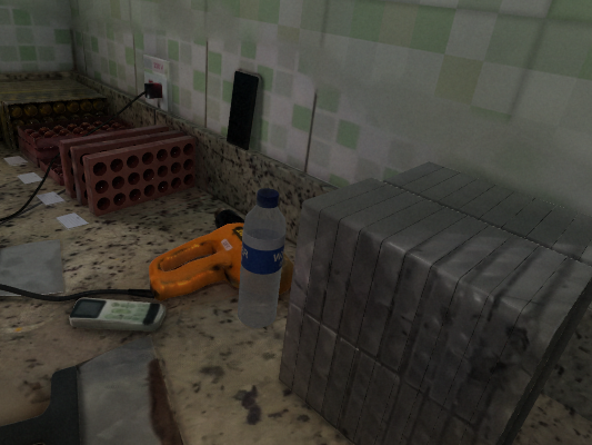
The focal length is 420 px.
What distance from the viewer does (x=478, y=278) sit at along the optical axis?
0.359 m

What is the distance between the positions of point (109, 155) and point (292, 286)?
0.585 metres

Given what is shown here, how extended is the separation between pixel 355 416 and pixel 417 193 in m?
0.272

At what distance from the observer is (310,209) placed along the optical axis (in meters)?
0.451

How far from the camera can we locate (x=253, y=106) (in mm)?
899

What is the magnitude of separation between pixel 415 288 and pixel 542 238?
0.161 metres

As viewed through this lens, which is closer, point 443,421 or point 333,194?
point 443,421

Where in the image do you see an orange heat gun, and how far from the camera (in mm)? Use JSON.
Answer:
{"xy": [223, 250], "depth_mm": 769}

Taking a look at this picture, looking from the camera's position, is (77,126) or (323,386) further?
(77,126)

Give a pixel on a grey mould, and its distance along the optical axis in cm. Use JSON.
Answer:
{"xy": [421, 342], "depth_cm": 39.9}

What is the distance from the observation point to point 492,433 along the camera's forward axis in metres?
0.371

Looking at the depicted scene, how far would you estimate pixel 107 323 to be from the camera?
2.030ft

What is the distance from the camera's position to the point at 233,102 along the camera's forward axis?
3.069ft

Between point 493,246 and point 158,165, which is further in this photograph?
point 158,165

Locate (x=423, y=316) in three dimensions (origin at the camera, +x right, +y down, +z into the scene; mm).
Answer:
(117, 86, 389)

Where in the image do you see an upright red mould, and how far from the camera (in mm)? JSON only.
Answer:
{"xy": [172, 165], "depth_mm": 1048}

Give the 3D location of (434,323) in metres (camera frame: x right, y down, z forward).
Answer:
(0.125, 0.090, 0.383)

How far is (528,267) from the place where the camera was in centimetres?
38.6

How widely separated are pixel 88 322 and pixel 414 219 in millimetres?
485

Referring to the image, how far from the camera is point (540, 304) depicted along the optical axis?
0.337m
